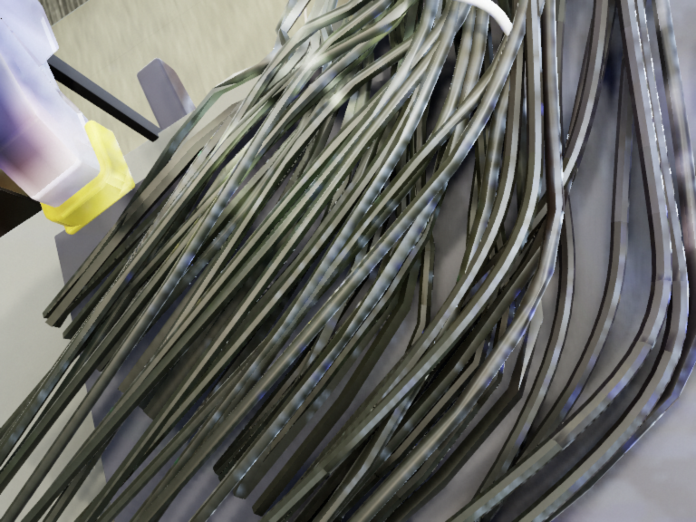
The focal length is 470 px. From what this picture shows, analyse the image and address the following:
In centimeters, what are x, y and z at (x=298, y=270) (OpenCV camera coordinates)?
(-1.4, 0.3, 13.2)

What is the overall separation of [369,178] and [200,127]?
0.376 feet

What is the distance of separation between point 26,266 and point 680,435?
26.3 cm

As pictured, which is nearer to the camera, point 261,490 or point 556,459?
point 556,459

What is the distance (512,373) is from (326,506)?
56mm

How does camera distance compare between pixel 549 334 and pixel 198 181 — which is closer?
pixel 549 334

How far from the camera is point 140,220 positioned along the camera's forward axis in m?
0.170

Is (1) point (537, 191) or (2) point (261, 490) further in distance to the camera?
(2) point (261, 490)

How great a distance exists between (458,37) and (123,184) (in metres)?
0.108

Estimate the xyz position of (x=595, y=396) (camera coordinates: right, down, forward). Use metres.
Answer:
(0.053, 0.029, 0.100)

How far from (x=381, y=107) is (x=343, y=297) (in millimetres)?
53

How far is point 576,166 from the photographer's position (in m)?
0.118

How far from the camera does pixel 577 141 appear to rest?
0.376ft

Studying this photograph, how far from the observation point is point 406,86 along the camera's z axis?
12.8cm

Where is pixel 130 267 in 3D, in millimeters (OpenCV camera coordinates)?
(-70, 2, 151)

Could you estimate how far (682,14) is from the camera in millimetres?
128

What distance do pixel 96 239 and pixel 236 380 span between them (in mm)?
92

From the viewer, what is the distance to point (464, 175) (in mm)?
138

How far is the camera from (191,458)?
0.125m

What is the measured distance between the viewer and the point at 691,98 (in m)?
0.123

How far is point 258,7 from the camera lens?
1430mm
